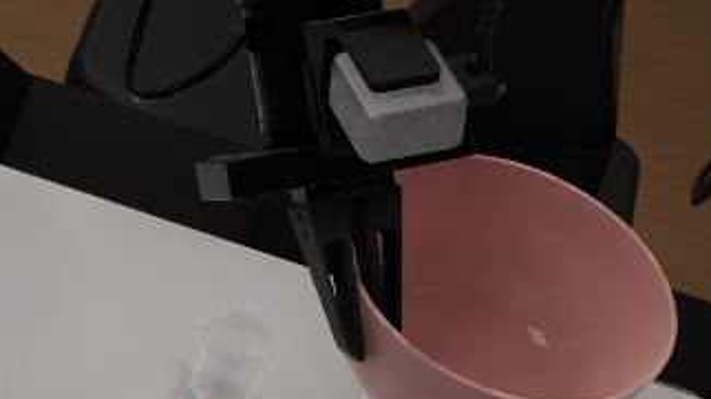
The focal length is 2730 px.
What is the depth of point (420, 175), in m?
1.19
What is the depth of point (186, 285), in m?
1.43
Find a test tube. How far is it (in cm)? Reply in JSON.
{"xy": [221, 391], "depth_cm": 123.3}
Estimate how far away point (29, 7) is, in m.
2.73
